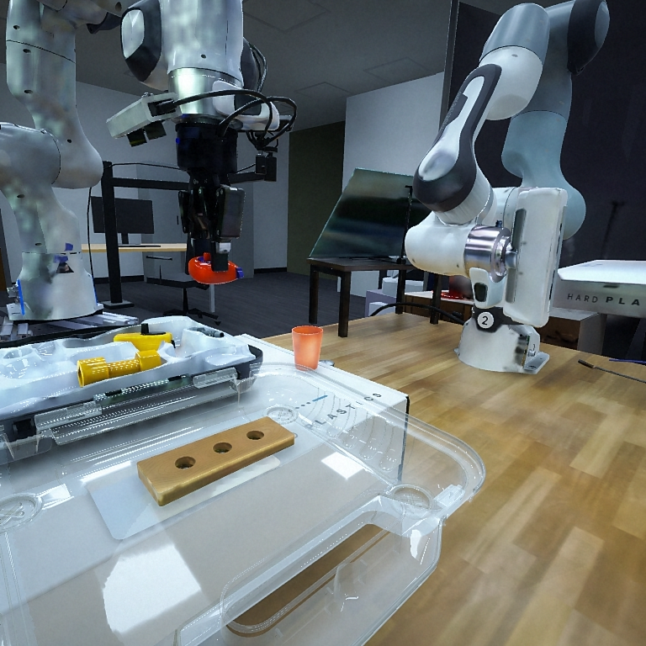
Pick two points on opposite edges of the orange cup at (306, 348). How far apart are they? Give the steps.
Physical size ≈ 3.4 cm
Edge pixels: (293, 348), (320, 348)
Size in the image = 320 - 293 = 27 px
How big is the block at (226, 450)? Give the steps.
Physical size ≈ 11.5 cm
Edge pixels: (145, 486), (283, 426)
Size in the image = √((283 - 145)² + (486 - 426)²) = 150 px
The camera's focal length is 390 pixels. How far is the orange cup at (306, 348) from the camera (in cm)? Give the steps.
Depth = focal length × physical size / size in the image = 390 × 3.4 / 27 = 49.1 cm
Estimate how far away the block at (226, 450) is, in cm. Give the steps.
Depth = focal length × physical size / size in the image = 390 × 11.5 / 150 = 29.9 cm
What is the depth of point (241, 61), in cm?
54.9
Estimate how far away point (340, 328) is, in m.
1.070
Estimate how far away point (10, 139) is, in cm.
72.6
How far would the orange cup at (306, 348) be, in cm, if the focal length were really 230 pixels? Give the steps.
Depth = focal length × physical size / size in the image = 230 × 3.4 / 27 = 29.0 cm
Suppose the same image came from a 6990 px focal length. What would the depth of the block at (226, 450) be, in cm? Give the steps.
Depth = focal length × physical size / size in the image = 6990 × 11.5 / 150 = 535.9 cm
